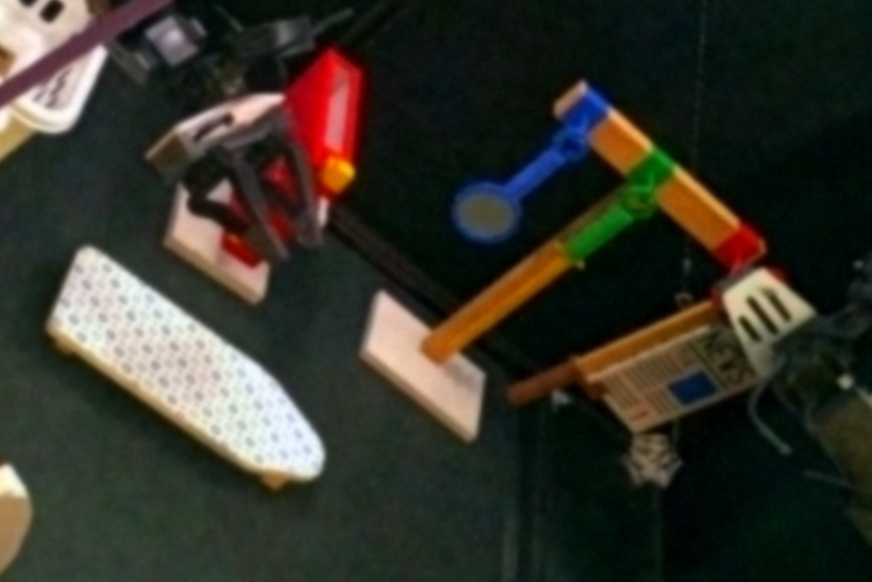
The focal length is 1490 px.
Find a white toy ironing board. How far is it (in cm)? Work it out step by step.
Location: (81, 320)
Opposite edges: (60, 286), (319, 471)
Size in the image = √((319 − 60)² + (471 − 286)²) = 318 px
Real size ≈ 27.9 cm
Distance = focal length × real size ÷ size in the image = 1490 × 27.9 ÷ 318 = 130.7 cm
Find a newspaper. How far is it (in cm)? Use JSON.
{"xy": [707, 369], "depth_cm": 137.4}
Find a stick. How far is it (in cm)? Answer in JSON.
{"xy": [695, 318], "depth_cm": 134.5}
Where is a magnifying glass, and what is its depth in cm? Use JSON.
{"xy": [484, 215], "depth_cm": 138.9}
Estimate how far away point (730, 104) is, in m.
1.450
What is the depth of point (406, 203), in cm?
158.5
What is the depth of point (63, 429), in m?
1.176
